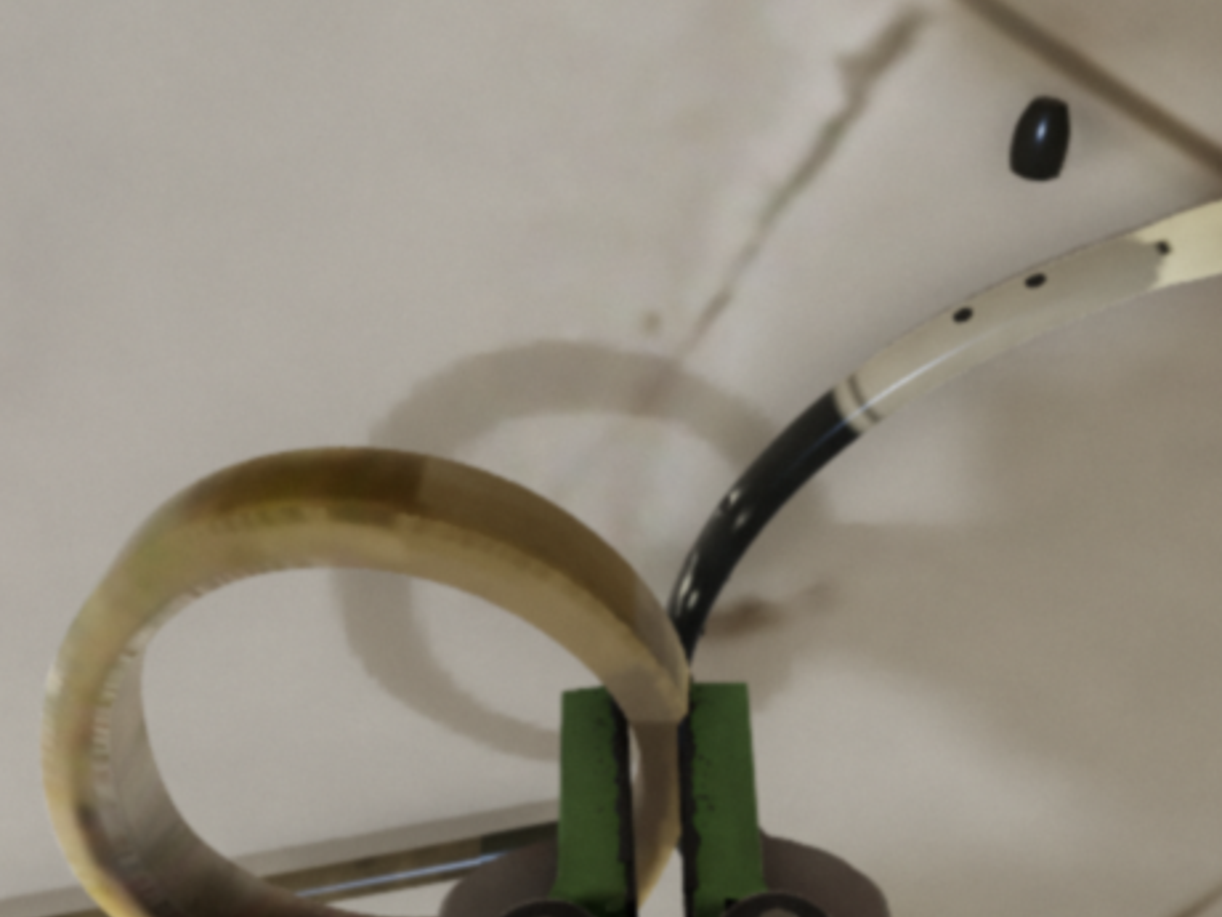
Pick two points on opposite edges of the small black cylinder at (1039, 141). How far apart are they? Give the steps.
Real span ≈ 1.2 cm
Edges: (1030, 180), (1051, 95)
Span in the image = sqrt((1051 - 1030)^2 + (180 - 95)^2) = 88 px
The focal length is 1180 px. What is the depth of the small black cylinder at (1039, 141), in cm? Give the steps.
Distance = focal length * real span / span in the image = 1180 * 1.2 / 88 = 16.1 cm
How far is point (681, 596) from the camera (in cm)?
19.3
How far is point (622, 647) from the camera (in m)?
0.14
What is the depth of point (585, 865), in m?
0.12
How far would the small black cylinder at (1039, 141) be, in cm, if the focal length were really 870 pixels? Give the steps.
Distance = focal length * real span / span in the image = 870 * 1.2 / 88 = 11.9 cm
